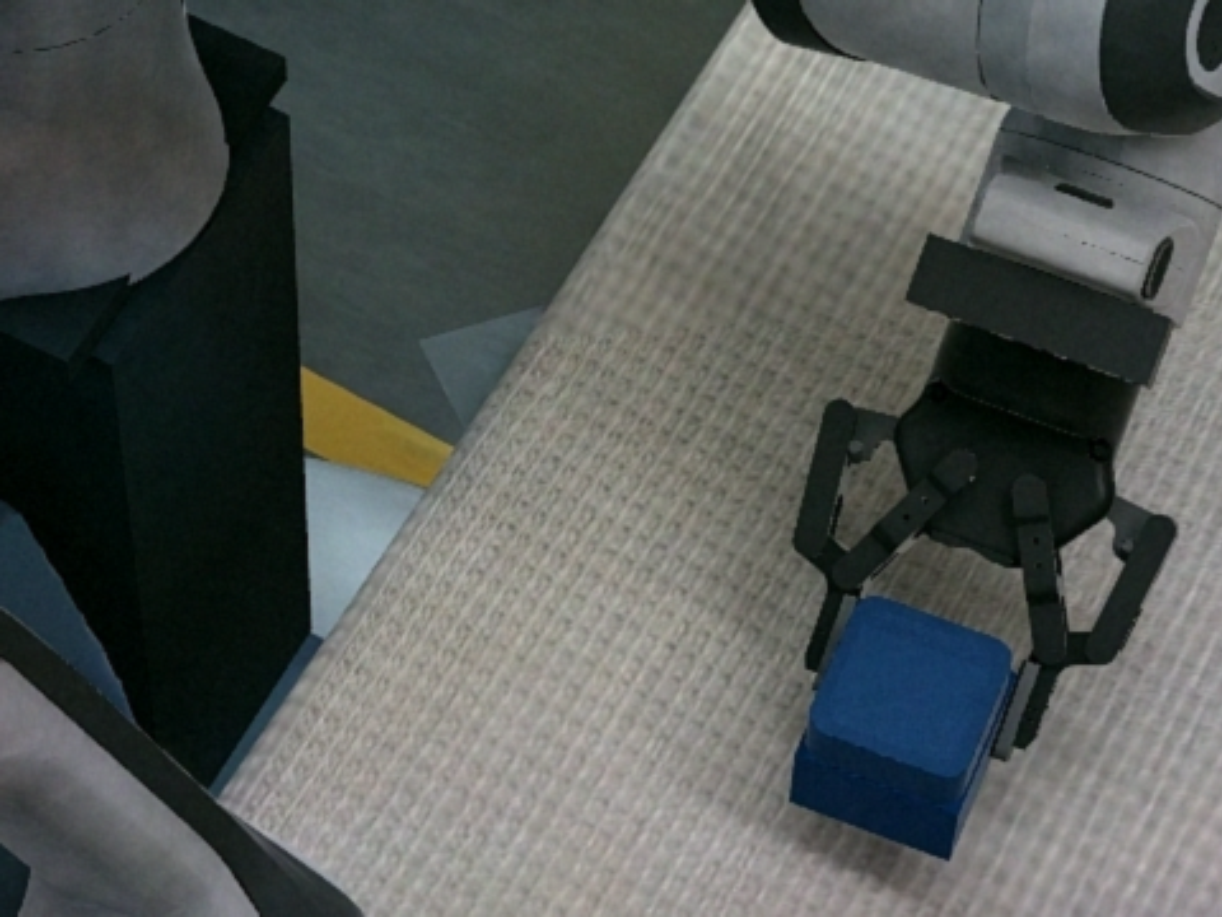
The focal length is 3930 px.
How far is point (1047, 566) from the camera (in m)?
1.423
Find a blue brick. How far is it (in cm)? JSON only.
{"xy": [907, 683], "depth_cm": 139.8}
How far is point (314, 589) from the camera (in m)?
2.175
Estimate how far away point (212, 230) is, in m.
1.592
